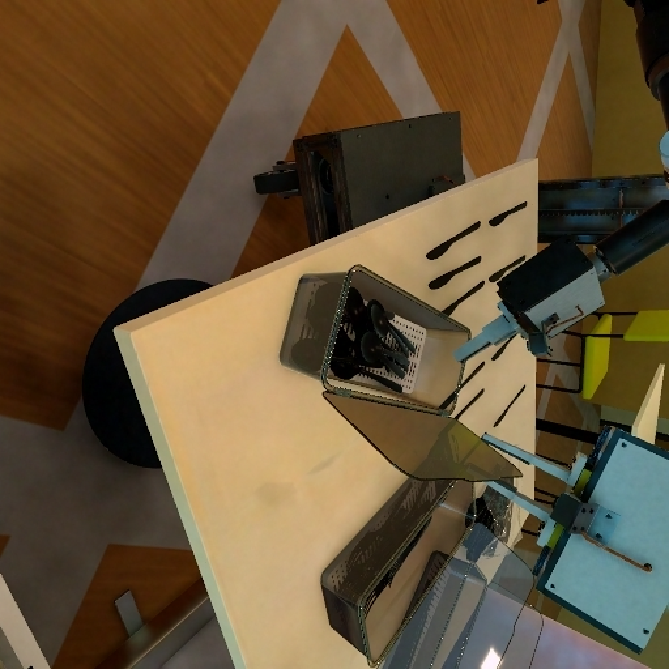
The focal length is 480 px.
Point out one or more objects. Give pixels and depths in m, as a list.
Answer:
- black spoon [371,354]: 0.495 m
- black knife [447,244]: 0.646 m

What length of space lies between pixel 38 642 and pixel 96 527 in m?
0.251

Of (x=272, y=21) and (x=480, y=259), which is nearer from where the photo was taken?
(x=480, y=259)

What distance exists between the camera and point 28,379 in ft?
3.134

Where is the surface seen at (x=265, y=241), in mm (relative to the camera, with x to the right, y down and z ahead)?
(-195, -266, 1369)

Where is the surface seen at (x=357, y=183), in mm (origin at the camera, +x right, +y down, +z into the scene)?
(50, -328, 1046)

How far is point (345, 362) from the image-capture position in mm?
497

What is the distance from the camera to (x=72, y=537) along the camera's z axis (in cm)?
106.8

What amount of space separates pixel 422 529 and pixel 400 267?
1.150 ft

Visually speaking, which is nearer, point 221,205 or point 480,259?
point 480,259

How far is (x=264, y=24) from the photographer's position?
49.64 inches

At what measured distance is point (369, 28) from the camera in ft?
5.161

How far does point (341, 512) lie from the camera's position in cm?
55.2

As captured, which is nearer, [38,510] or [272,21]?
[38,510]

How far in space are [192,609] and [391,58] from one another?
182.6 centimetres

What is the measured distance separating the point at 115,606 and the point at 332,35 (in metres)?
1.674

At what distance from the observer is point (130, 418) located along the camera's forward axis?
1118mm

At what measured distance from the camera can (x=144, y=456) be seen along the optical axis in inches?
45.71
